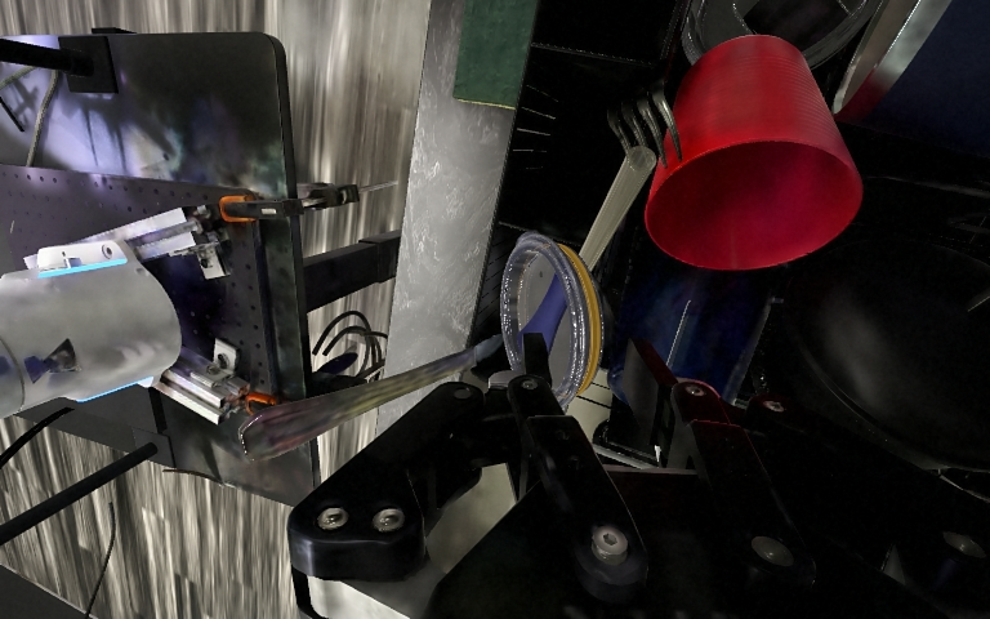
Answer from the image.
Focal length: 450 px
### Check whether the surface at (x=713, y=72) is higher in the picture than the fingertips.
yes

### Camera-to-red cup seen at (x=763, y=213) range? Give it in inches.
8.6

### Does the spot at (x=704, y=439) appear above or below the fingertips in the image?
below

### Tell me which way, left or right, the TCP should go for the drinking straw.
right

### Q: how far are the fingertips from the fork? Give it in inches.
4.5

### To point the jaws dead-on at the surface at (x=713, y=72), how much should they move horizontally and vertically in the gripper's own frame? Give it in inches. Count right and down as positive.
(2.3, -4.1)

